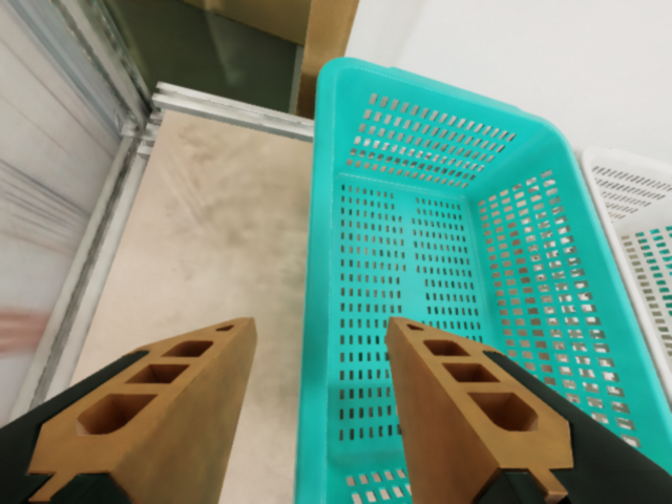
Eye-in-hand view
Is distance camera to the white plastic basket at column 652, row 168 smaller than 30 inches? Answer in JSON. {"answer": true}
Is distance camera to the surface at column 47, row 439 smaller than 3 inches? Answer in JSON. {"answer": true}
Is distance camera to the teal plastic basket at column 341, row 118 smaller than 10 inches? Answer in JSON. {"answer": true}
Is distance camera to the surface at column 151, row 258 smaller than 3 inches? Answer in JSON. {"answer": false}
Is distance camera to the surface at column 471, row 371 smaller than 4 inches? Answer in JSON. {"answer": true}
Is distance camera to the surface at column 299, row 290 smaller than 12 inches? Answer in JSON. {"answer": true}
